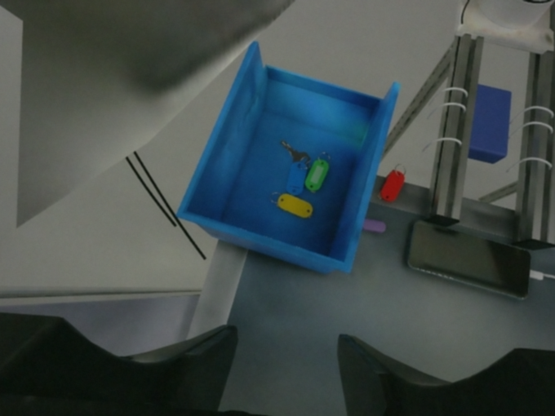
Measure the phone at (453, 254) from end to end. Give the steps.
Physical span ≈ 15.9 cm
Edge pixels: (408, 242), (529, 276)
Span in pixels = √((529 − 408)² + (276 − 242)²) = 126 px
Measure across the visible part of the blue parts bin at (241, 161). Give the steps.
Physical span ≈ 16.6 cm
Edge pixels: (210, 134), (374, 181)
Span in pixels = √((374 − 210)² + (181 − 134)²) = 171 px
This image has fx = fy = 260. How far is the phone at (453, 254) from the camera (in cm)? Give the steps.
Depth = focal length × physical span / span in pixels = 260 × 15.9 / 126 = 32.8 cm
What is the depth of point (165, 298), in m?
0.274
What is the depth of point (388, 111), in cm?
27.0
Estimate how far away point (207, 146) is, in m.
0.256
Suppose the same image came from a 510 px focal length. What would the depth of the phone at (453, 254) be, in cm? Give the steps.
Depth = focal length × physical span / span in pixels = 510 × 15.9 / 126 = 64.4 cm
